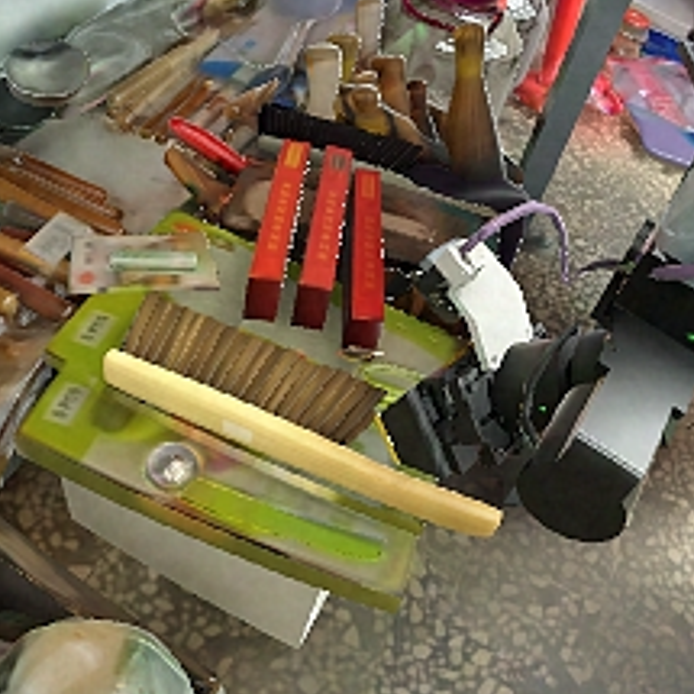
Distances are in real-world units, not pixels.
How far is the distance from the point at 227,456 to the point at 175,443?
0.042m

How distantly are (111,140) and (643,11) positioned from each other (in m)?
1.330

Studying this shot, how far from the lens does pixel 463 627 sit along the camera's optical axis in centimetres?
75.6

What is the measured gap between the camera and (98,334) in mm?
630

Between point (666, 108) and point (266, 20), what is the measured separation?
948 millimetres

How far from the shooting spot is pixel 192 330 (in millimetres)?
609

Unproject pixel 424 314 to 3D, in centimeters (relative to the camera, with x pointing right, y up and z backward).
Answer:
(7.1, 3.0, -70.7)

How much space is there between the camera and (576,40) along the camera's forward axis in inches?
35.76

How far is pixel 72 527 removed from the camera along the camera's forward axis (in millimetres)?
748

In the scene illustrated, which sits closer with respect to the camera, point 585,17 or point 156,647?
point 156,647

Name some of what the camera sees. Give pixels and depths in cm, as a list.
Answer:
- long red box (363, 217): 71.0 cm
- yellow wooden brush (217, 372): 59.0 cm

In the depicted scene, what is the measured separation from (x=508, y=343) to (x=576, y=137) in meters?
1.127

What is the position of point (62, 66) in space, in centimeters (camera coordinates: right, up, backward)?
(-31.9, 30.0, -77.1)

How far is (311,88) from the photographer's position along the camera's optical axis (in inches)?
36.33

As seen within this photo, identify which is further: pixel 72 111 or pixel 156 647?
pixel 72 111

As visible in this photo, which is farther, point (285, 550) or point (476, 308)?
point (285, 550)

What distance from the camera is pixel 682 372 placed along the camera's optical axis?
0.353 m

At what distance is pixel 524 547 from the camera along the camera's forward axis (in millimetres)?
830
